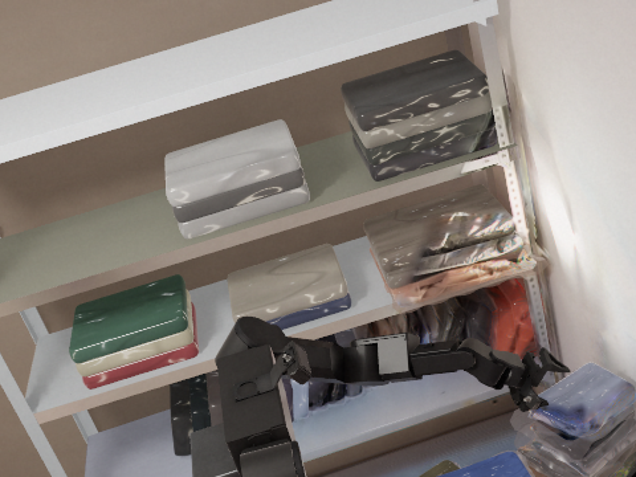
<question>Camera distance of the point at (96, 358)? Answer in a sentence.</question>
<answer>In camera coordinates, the point at (96, 358) has a depth of 2.47 m.</answer>
<question>Camera distance of the point at (256, 195)? Answer in a sentence.</question>
<answer>In camera coordinates, the point at (256, 195) has a depth of 2.31 m.</answer>
<question>Camera distance of the point at (472, 223)? Answer in a sentence.</question>
<answer>In camera coordinates, the point at (472, 223) has a depth of 2.48 m.</answer>
